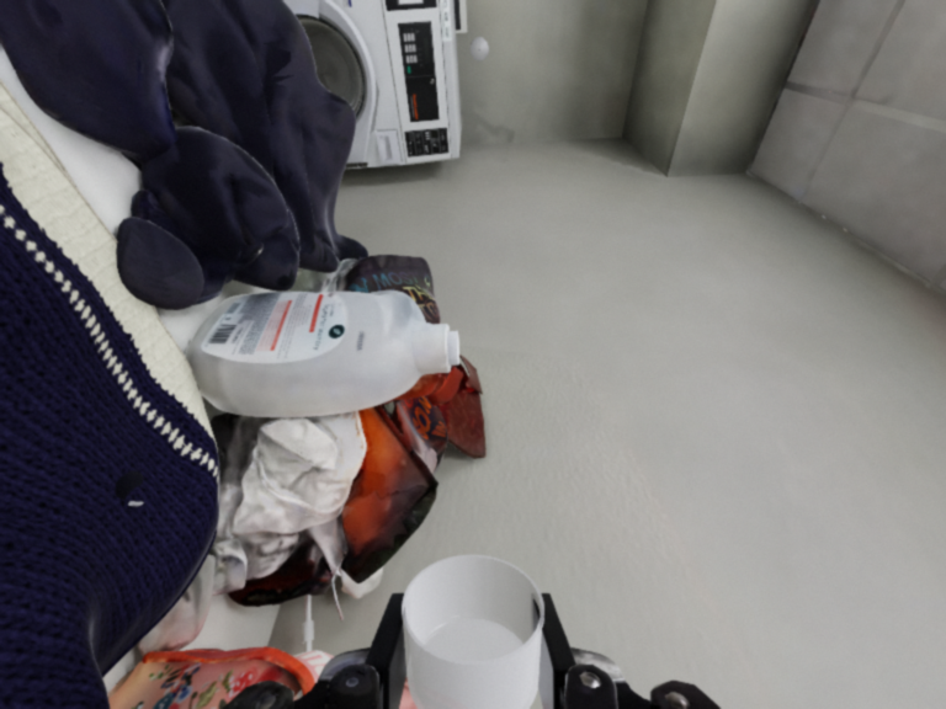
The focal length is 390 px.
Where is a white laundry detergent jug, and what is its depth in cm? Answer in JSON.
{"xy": [378, 355], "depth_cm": 40.6}
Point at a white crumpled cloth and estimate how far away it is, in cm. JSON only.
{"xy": [328, 458], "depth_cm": 42.1}
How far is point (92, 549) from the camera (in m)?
0.252
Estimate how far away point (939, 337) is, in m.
0.941
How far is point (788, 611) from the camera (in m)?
0.546
